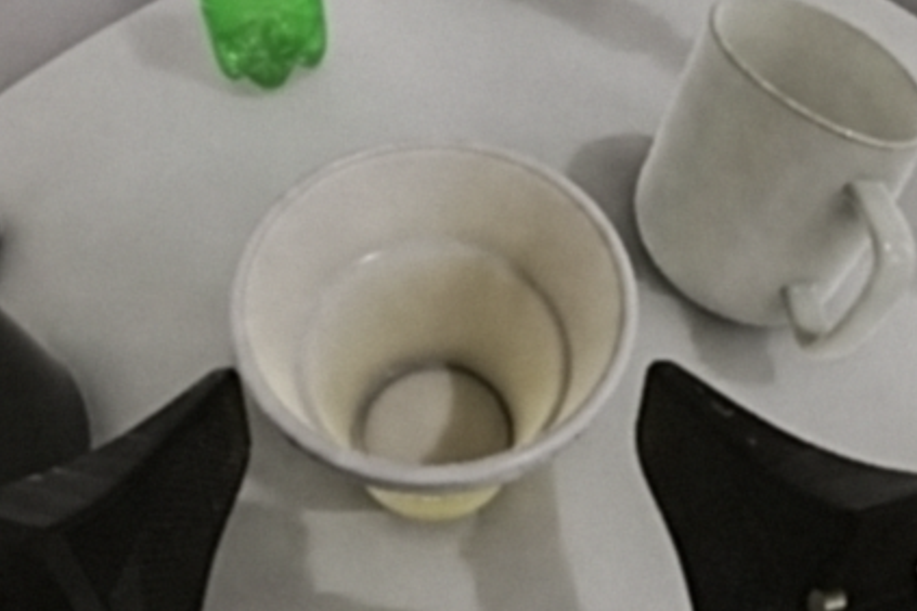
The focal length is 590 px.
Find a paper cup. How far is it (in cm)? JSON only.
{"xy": [406, 330], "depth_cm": 16.6}
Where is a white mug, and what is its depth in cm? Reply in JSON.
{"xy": [777, 237], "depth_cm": 15.8}
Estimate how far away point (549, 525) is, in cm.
15.7
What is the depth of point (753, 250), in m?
0.166
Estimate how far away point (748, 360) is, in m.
0.186
